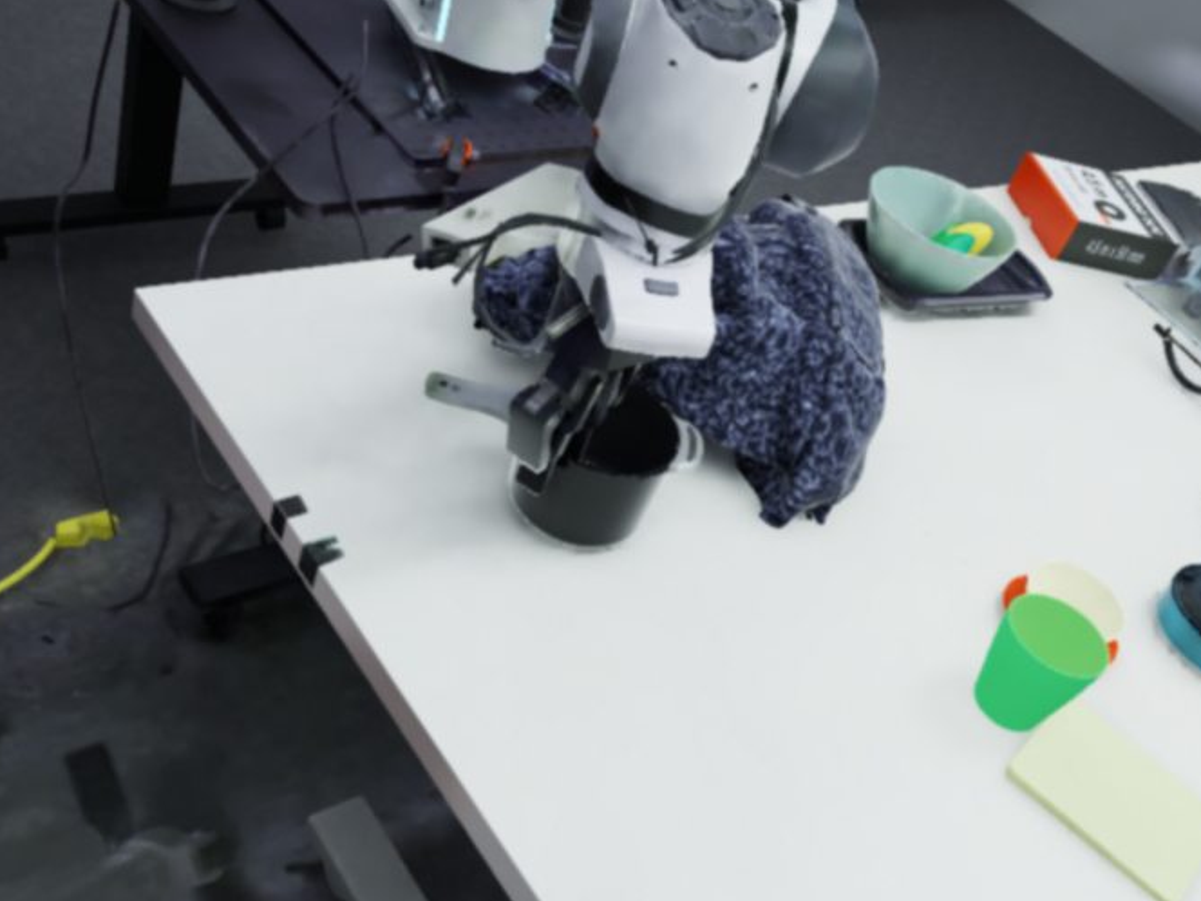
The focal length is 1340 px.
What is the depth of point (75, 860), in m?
1.48
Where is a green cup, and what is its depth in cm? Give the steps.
Pixel: (1026, 672)
Edge pixels: (982, 712), (1081, 613)
Size in the image = sqrt((1081 - 982)**2 + (712 - 613)**2) = 140 px
True size ~ 10.1 cm
Depth = focal length * true size / size in the image = 1340 * 10.1 / 140 = 96.7 cm
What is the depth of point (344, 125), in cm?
141.1
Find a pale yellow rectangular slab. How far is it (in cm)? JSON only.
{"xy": [1122, 791], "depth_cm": 95.2}
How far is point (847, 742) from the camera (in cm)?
91.2
